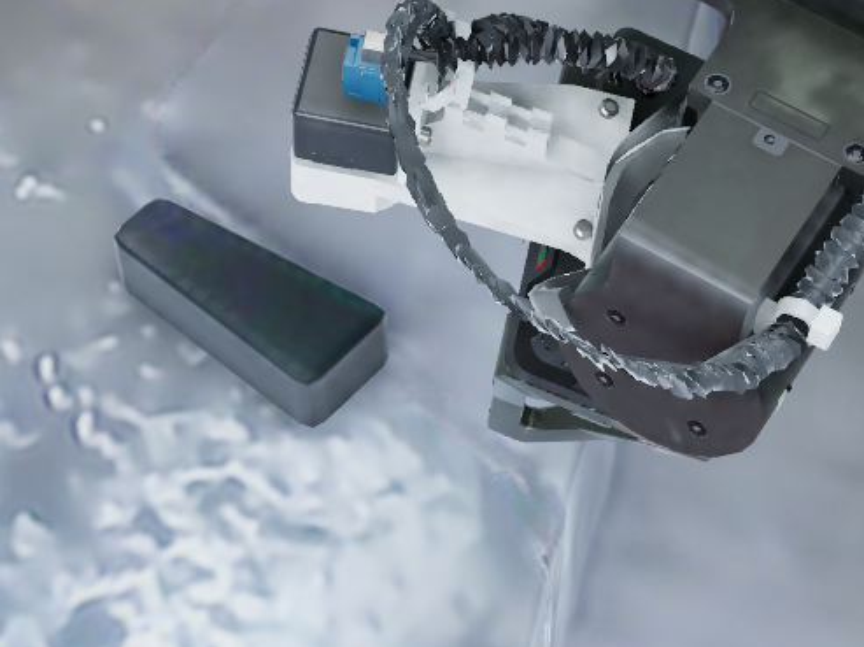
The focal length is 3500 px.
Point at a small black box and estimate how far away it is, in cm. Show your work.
Position in the image: (242, 319)
Endpoints: (136, 212), (365, 383)
Size in the image = √((365 − 136)² + (383 − 212)²) = 286 px
True size ≈ 9.3 cm
Distance = focal length × true size / size in the image = 3500 × 9.3 / 286 = 113.8 cm
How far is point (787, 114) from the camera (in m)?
0.844
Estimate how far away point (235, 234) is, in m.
1.137
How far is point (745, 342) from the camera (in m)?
0.813
